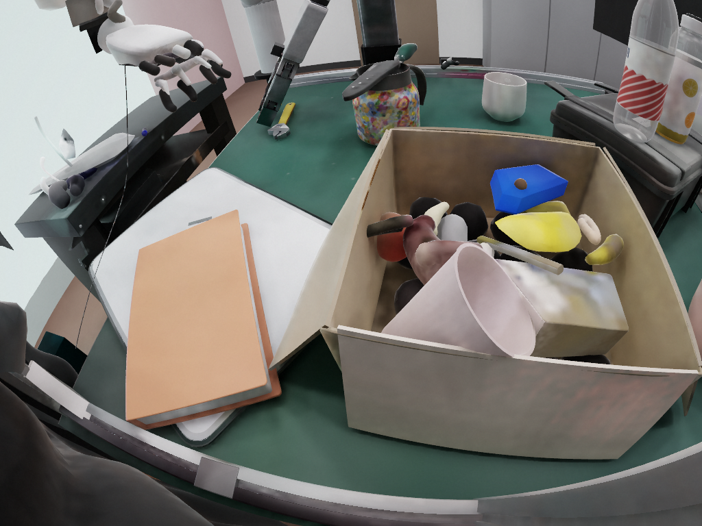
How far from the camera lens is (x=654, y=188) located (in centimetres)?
26.9

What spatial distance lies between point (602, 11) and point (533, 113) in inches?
22.49

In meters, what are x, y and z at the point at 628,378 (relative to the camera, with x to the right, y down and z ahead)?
(0.165, 0.069, 0.141)

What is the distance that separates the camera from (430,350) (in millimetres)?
176

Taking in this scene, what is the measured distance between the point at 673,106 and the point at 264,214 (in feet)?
1.94

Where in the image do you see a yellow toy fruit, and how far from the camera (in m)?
(600,255), 0.231 m

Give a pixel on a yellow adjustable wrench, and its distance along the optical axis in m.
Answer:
[283, 132], 0.635 m

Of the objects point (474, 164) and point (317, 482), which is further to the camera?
point (474, 164)

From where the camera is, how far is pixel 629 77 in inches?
9.75

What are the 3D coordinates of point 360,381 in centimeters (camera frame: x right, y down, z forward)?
(0.7, 7.9, 21.2)

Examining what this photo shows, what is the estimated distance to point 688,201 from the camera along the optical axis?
34.1 centimetres

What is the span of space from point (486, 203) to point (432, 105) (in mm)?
398

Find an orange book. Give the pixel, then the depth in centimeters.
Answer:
[210, 331], 29.6 centimeters

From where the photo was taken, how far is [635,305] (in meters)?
0.22

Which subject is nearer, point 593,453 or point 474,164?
point 593,453

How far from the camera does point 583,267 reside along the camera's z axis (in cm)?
27.5

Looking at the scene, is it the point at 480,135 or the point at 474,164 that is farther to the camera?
the point at 474,164

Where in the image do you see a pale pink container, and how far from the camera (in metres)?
(474,285), 0.229 metres

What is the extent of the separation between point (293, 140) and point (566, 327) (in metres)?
0.58

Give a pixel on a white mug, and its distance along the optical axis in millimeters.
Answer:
(511, 92), 518 millimeters

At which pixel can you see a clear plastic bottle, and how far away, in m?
[642, 124], 0.264 m

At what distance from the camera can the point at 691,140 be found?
0.29 meters

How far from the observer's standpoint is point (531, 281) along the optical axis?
21.8cm
